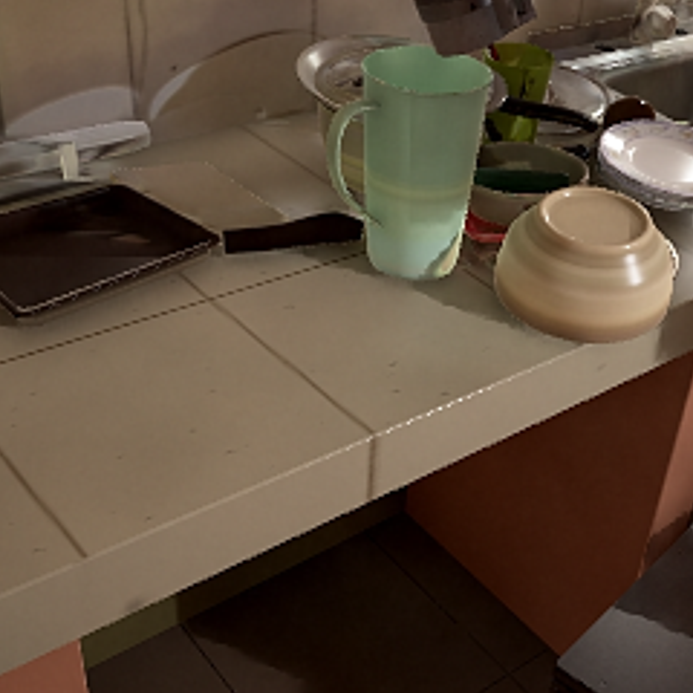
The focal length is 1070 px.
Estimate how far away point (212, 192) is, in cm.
122.5
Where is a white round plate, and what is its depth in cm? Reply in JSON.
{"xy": [671, 168], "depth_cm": 136.9}
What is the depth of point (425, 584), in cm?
196.1
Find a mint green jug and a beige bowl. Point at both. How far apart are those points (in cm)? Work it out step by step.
Mint green jug: pixel (411, 194), depth: about 105.8 cm
Beige bowl: pixel (622, 290), depth: about 104.5 cm
Offset in the image plane: about 22.7 cm
Depth offset = 105.8 - 104.5 = 1.3 cm
Total distance = sqrt(offset in the image plane^2 + depth offset^2) = sqrt(22.7^2 + 1.3^2) = 22.7 cm
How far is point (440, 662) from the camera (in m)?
1.82
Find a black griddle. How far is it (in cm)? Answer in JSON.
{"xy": [134, 238], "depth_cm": 113.2}
